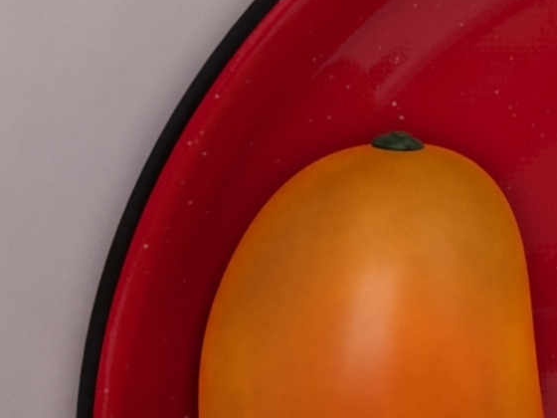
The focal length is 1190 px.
[INFO] closer to camera (the surface at (201, 20) vs the surface at (310, 394)): the surface at (310, 394)
[INFO] depth to the surface at (131, 285): 8 inches
[INFO] depth of the surface at (381, 173): 8 inches
[INFO] the surface at (425, 414) z-depth: 7 inches
[INFO] range to the surface at (247, 264): 8 inches
[INFO] lens-to-surface at (209, 114) distance: 8 inches
[INFO] estimated 3D distance, the surface at (209, 114) to the surface at (310, 394): 2 inches
